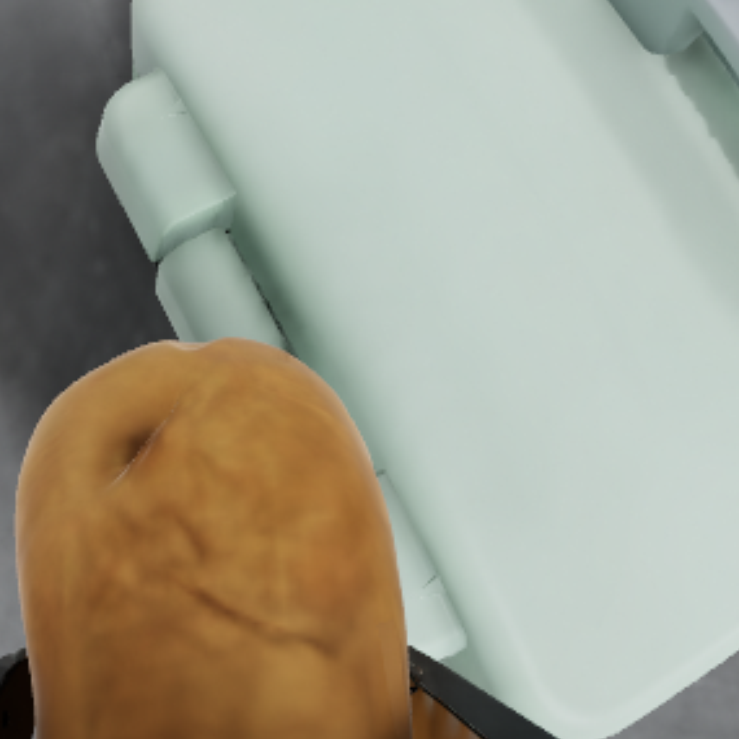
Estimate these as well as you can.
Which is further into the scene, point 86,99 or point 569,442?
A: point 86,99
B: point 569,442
A
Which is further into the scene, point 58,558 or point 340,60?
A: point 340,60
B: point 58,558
A
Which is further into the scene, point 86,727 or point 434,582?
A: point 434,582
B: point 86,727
A
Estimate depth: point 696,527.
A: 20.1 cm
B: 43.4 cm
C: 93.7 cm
A
